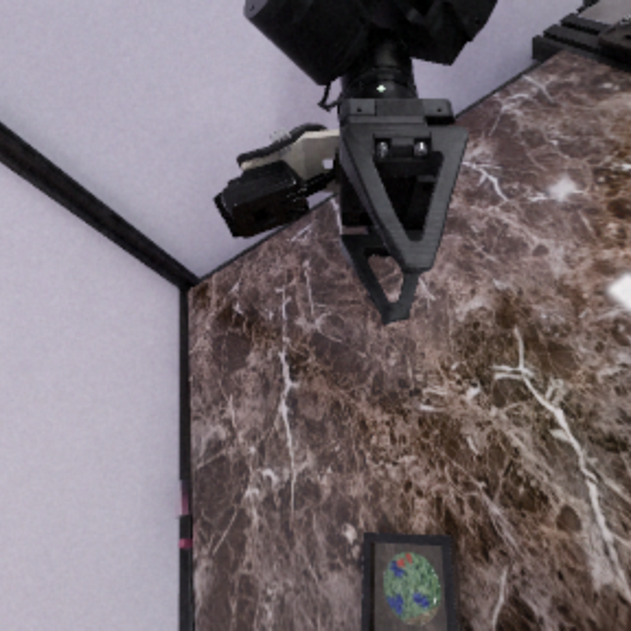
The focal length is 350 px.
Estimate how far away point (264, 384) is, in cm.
43.4
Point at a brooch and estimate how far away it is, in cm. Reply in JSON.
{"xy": [417, 583], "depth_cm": 25.8}
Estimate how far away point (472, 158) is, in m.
0.488
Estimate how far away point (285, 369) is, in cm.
43.2
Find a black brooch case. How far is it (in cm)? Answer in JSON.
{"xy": [373, 577], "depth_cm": 27.2}
